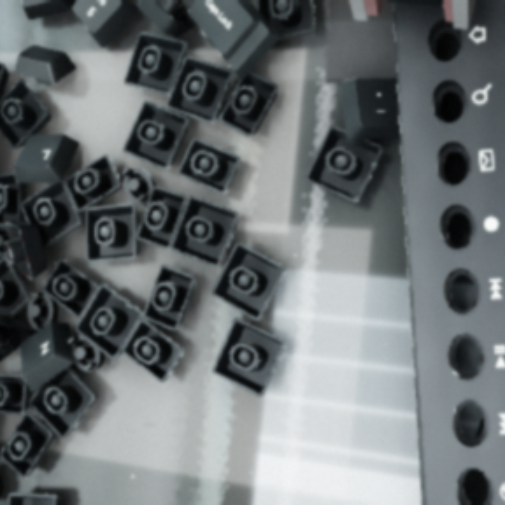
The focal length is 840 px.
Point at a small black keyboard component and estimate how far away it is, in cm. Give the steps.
Position in the image: (81, 349)
Edge pixels: (70, 339), (98, 367)
Size in pixels = √((98 − 70)² + (367 − 339)²) = 40 px
Real size ≈ 1.3 cm
Depth = focal length × real size ÷ size in pixels = 840 × 1.3 ÷ 40 = 27.3 cm
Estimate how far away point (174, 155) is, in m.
0.26
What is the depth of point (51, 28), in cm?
28.9
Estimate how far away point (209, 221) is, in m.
0.25
